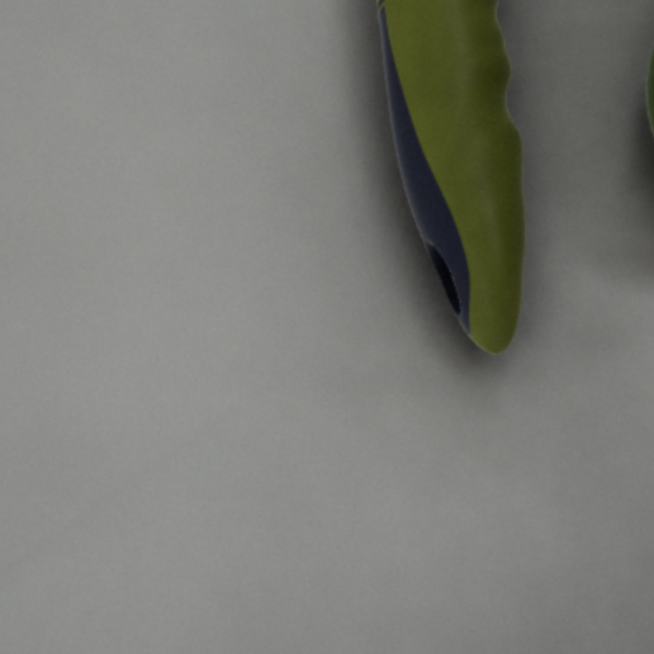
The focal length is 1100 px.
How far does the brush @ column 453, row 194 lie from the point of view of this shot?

23.9 centimetres

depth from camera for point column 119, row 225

26.4 centimetres

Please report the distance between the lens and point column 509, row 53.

27.5 centimetres

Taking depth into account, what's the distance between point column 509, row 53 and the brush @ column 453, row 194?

5.6 centimetres

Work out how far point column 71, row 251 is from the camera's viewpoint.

26.2 centimetres

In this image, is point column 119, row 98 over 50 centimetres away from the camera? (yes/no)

no

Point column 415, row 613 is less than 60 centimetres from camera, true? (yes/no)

yes

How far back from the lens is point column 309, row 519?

25.5 centimetres

